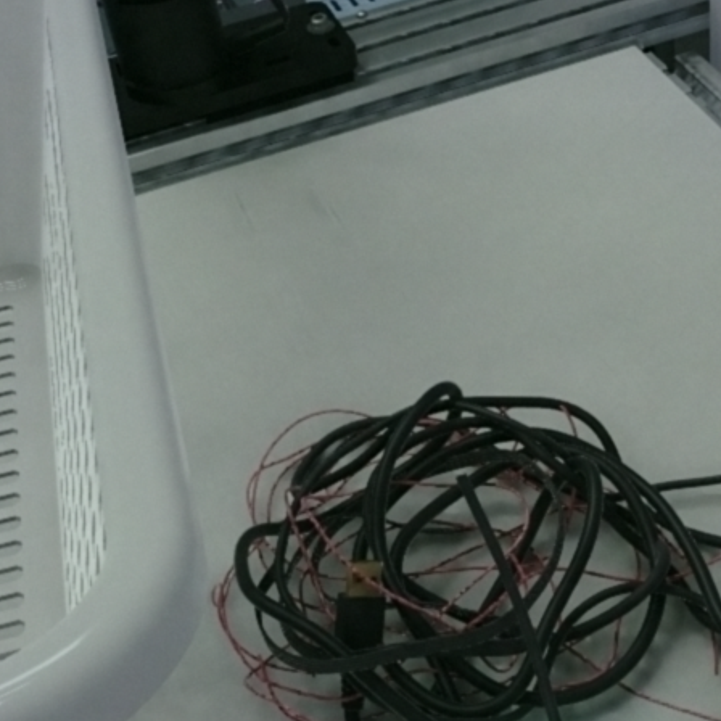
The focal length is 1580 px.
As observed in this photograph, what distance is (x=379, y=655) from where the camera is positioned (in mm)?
527

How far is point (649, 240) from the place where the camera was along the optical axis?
0.76 meters

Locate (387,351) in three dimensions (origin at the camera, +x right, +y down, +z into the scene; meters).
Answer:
(0.012, -0.004, 0.724)

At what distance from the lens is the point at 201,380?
728 millimetres

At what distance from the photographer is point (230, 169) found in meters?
0.86

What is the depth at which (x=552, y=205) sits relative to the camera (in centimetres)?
79.4

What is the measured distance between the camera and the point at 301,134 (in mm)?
915

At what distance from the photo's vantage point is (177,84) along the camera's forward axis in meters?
0.88

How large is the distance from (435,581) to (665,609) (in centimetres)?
8.9

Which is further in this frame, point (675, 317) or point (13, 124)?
point (675, 317)

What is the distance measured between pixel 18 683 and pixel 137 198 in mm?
685

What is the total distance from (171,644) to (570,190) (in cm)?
63.0

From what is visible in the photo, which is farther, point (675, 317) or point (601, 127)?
point (601, 127)

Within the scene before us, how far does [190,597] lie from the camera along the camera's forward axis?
0.664 feet

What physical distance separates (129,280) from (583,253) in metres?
0.52

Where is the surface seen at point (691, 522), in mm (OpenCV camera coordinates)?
(130, 63, 617)

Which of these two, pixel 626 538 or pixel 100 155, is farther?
pixel 626 538

